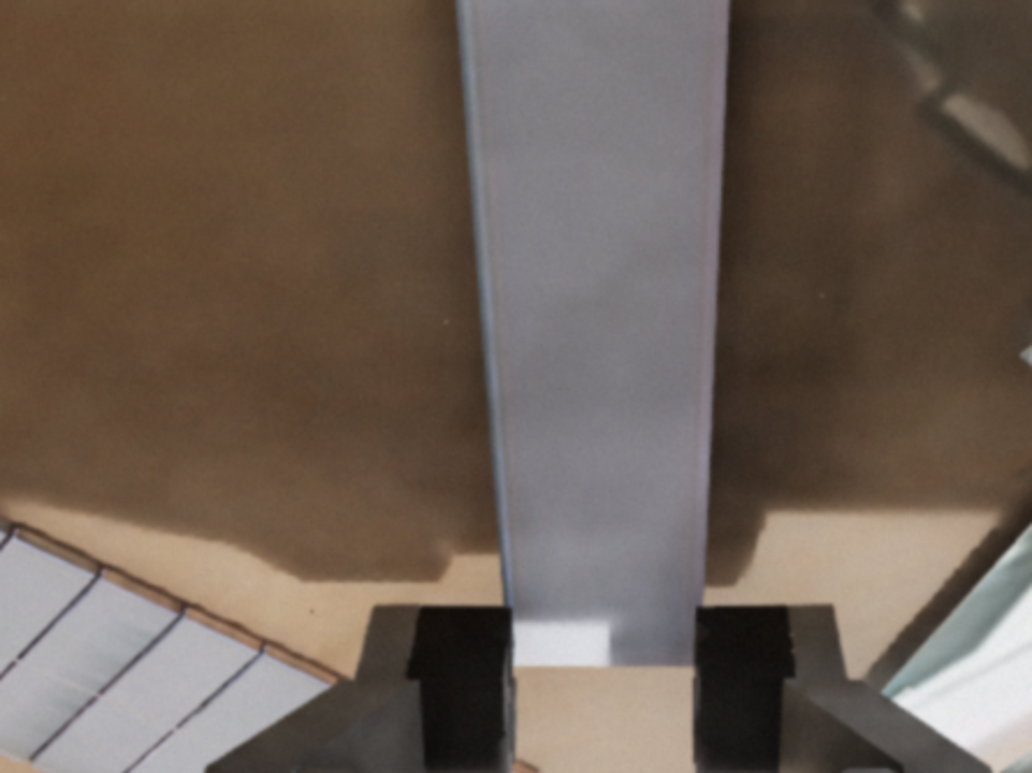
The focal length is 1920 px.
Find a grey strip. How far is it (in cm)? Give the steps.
Pixel: (594, 511)
Endpoints: (482, 333), (714, 333)
Apparent size = 714 − 482 = 232 px
Actual size ≈ 2.1 cm
Depth = focal length × actual size ÷ apparent size = 1920 × 2.1 ÷ 232 = 17.4 cm
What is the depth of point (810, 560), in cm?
21.5
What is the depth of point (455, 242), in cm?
18.1
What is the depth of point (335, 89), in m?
0.168
